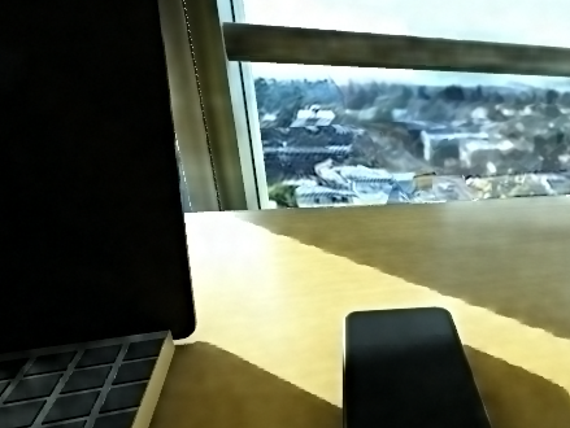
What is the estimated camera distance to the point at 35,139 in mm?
288

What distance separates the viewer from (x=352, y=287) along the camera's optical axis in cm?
30.5

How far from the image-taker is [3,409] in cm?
21.2

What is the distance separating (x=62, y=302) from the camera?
0.889ft

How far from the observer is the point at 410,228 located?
0.410 m

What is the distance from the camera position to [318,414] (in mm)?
189

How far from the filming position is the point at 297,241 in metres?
0.402

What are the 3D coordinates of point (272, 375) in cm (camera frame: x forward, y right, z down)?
(22.3, -0.1, 8.6)

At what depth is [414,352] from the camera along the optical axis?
189 mm
